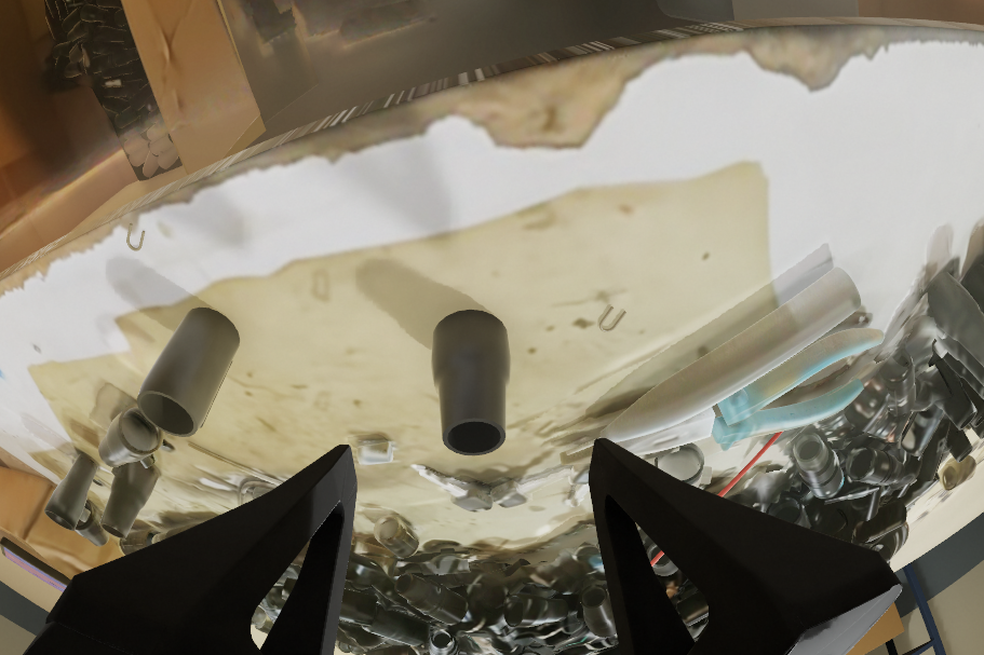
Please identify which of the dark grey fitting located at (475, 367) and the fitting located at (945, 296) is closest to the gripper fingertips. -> the dark grey fitting
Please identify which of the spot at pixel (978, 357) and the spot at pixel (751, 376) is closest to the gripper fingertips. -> the spot at pixel (751, 376)
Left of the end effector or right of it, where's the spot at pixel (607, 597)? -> right
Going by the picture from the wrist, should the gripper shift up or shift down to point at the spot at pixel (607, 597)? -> down
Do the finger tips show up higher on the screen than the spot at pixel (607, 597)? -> yes
